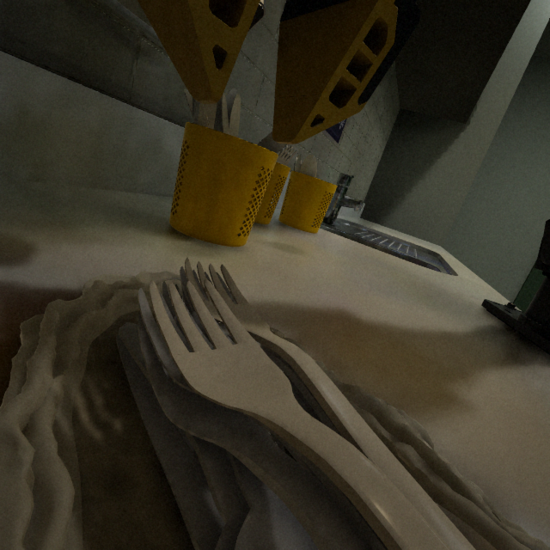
- Along the viewing direction, how far away is the yellow utensil cup at (226, 190) (cm)? Digits only.
= 31.9
- If I'm looking through this camera, how far away is the fork at (257, 383) (cm)? Digits only.
= 7.8
- Depth to the surface at (544, 402), please. Measure in cm. Digits only.
= 22.5
